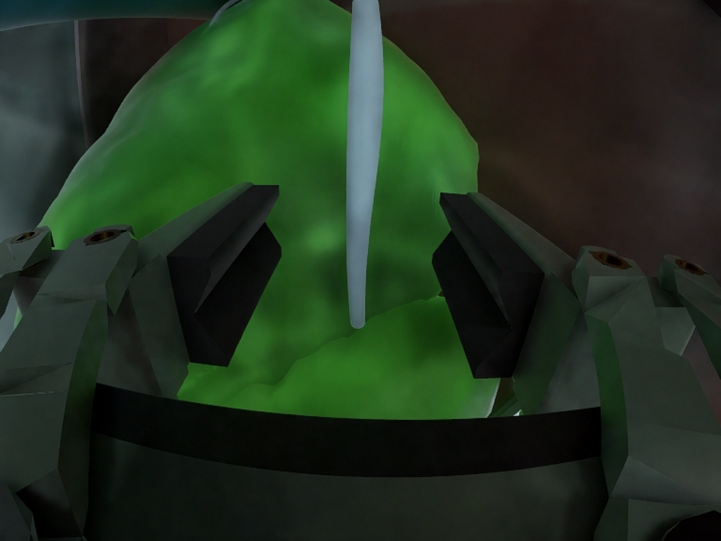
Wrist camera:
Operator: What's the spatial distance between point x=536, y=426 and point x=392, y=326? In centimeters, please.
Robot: 11.4
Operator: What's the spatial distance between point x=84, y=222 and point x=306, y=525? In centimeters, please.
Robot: 12.8
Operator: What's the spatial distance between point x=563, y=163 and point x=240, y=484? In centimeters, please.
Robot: 26.1
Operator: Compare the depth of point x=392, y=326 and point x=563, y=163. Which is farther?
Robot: point x=563, y=163
